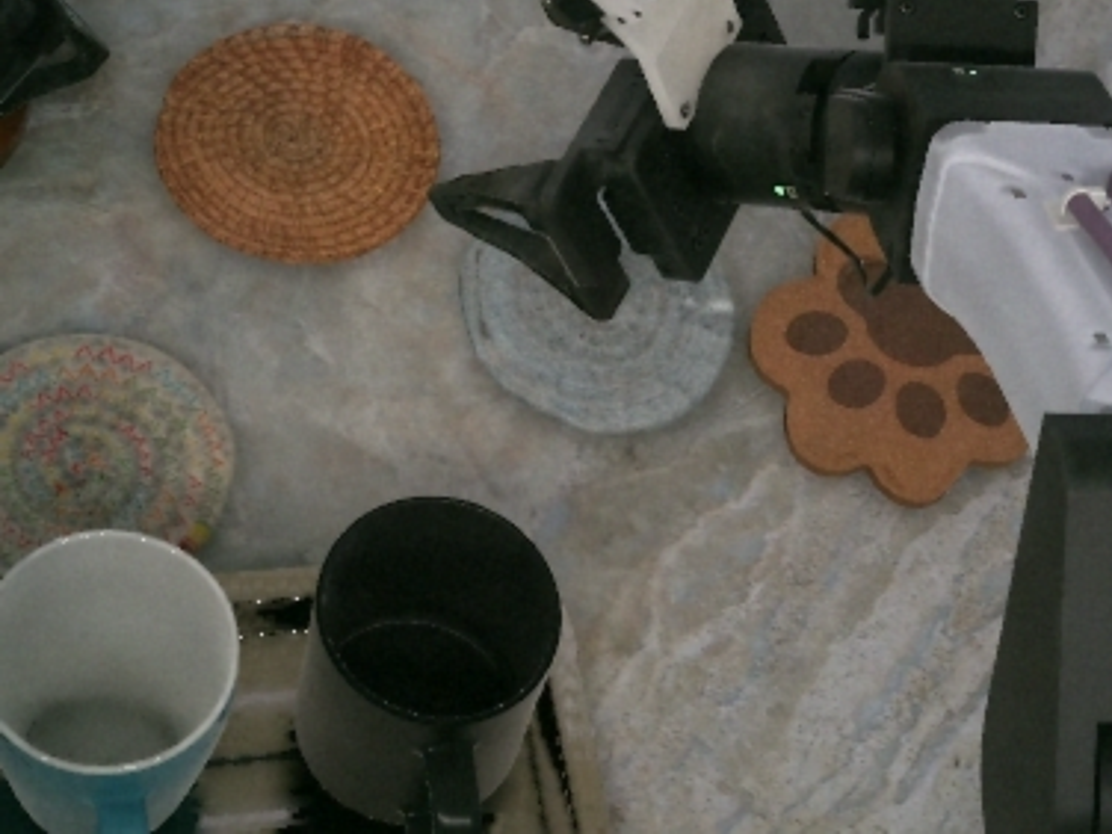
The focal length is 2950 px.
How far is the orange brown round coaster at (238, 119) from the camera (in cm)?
112.6
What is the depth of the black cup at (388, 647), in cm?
95.9
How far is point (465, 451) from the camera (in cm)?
110.0
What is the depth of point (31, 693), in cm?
98.9
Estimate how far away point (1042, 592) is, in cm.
73.1
